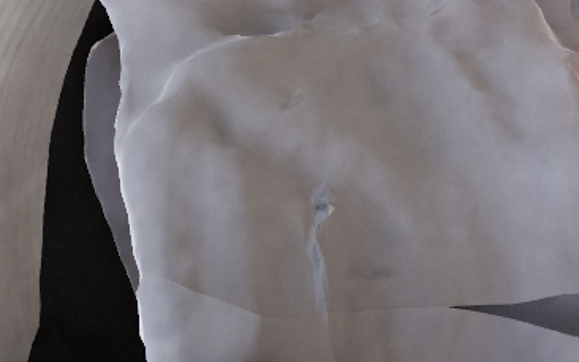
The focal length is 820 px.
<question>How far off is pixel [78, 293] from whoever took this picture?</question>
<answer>0.327 metres</answer>
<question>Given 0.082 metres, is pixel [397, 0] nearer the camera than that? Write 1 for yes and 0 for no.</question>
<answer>0</answer>
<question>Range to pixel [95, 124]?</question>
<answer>0.276 metres</answer>
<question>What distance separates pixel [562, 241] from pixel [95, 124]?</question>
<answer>0.177 metres</answer>
